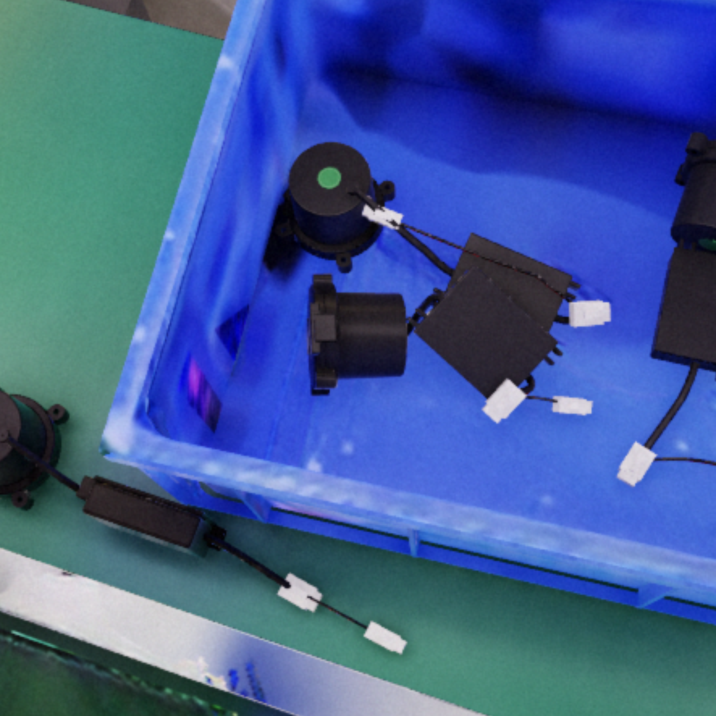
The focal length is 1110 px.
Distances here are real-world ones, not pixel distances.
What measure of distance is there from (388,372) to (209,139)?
0.190 meters

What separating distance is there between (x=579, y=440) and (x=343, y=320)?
17.5cm

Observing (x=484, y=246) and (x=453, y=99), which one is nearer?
(x=484, y=246)

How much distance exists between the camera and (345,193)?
28.63 inches

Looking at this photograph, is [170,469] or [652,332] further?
[652,332]

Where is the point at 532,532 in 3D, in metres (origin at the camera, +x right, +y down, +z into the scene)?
(0.087, 0.087, 0.557)

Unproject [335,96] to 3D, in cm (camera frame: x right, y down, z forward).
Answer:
(-1.7, -19.4, 82.0)

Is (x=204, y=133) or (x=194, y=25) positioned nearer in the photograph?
(x=204, y=133)

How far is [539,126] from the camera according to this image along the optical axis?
80.2 cm

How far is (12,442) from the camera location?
694 millimetres

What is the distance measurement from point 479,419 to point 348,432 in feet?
0.286

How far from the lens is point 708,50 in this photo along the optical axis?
70.5cm

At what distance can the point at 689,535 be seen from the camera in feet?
2.324

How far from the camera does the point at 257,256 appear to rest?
76.8cm

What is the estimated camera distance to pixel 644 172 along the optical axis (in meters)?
0.785

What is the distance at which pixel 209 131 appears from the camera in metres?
0.637

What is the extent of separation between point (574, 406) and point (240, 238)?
240 millimetres

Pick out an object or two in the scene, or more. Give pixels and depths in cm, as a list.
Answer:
- black cylindrical component (343, 197): 72.6 cm
